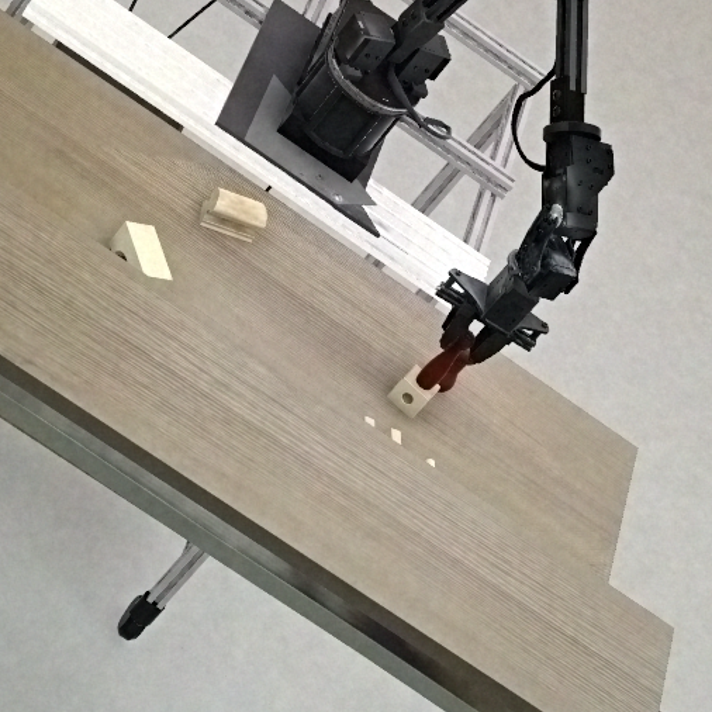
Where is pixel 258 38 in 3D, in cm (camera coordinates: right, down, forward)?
(-9.4, -30.5, 288.6)

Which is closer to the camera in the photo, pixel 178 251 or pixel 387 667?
pixel 387 667

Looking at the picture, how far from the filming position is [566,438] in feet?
9.07

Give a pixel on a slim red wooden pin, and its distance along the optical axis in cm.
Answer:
(441, 366), 261.6 cm

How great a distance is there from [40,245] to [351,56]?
0.53 metres

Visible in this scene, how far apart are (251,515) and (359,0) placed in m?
0.82

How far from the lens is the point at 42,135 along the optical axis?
2.61 m

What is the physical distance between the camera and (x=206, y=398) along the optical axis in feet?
7.50

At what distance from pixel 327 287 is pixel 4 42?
0.36 meters

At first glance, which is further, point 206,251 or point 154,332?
point 206,251

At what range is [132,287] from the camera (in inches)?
91.39

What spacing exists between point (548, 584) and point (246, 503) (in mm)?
284

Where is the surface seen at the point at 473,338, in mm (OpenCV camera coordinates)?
(102, -15, 2599)

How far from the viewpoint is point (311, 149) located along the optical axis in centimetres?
280.5

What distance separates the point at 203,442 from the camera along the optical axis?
2.25 meters

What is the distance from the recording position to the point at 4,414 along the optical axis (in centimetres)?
237.7

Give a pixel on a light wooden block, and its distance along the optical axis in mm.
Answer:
(246, 217), 2654 mm

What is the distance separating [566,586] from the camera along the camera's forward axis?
2.39 m

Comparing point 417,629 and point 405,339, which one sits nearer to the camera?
point 417,629

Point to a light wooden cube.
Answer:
[400, 394]
